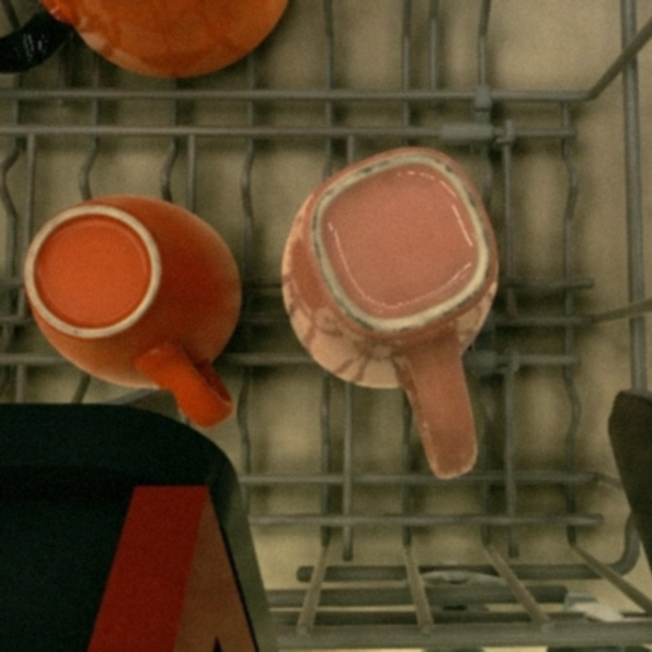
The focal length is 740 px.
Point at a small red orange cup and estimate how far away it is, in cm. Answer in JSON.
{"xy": [83, 289], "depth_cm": 21.1}
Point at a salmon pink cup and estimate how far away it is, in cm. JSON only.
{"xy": [408, 316], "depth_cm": 17.7}
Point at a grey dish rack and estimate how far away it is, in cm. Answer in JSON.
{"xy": [455, 599], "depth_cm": 21.0}
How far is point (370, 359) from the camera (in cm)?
19.7
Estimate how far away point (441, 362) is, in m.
0.194
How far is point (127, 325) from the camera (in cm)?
20.8
